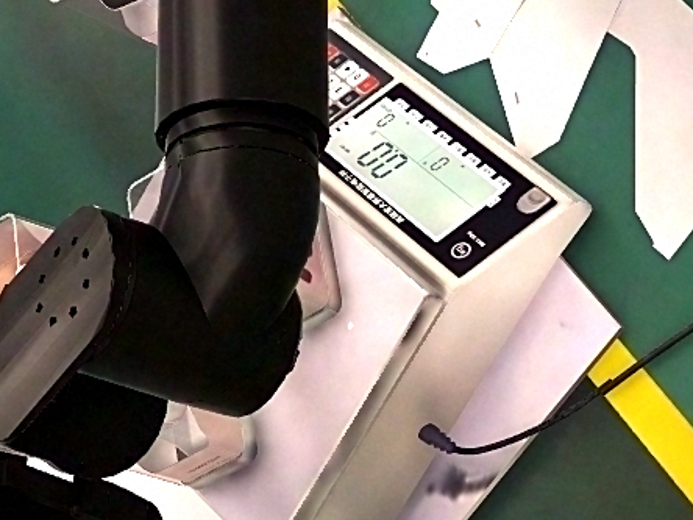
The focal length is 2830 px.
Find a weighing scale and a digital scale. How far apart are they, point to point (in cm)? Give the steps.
Weighing scale: at (309, 403), depth ≈ 192.2 cm
Digital scale: at (450, 224), depth ≈ 192.9 cm
Difference in the image plane ≈ 15.5 cm
Depth difference = 192.9 - 192.2 = 0.7 cm
Total distance = √(difference in the image plane² + depth difference²) = √(15.5² + 0.7²) = 15.5 cm
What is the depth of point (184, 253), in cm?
132.9
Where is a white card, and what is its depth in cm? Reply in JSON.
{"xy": [486, 21], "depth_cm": 204.7}
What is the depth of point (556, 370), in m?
1.903
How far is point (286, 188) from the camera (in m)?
1.333
